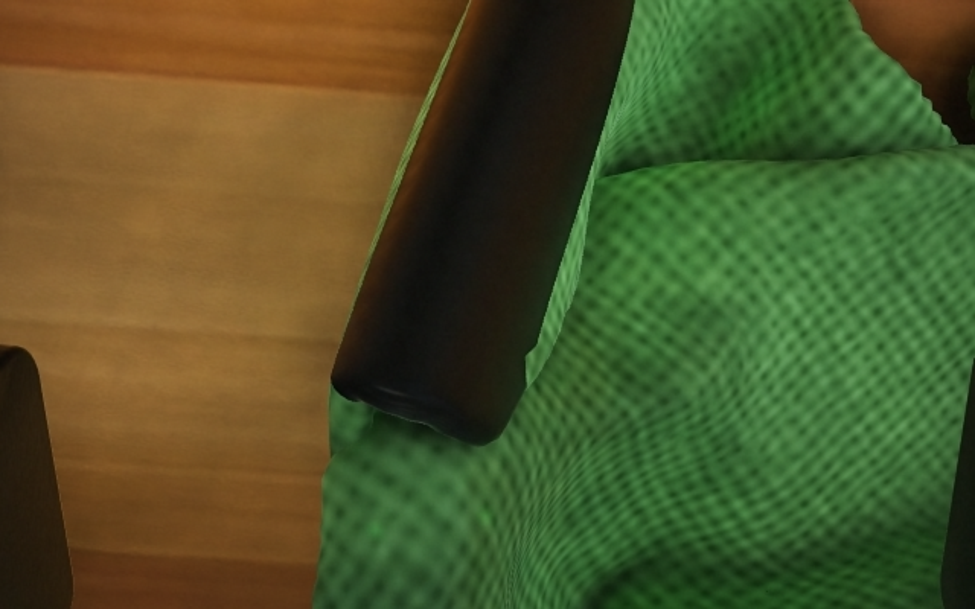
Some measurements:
**Question:** How much lateral travel brings the tool tip in line with point (264, 353)?
**Answer:** Left: 2.7 centimetres

**Question:** Is the robot's tool lined up with point (296, 605), allowing 3 centimetres of error? Answer yes or no.
**Answer:** No

**Question:** If I wanted my jaws lined up with point (287, 250), how far would I slide sideways?
**Answer:** Left: 2.4 centimetres

**Question:** Along the approach vector, what's the offset from the TCP to point (296, 605)?
**Answer:** 4.6 centimetres

**Question:** Distance the end effector must still advance to come level with point (287, 250)?
**Answer:** 4.7 centimetres

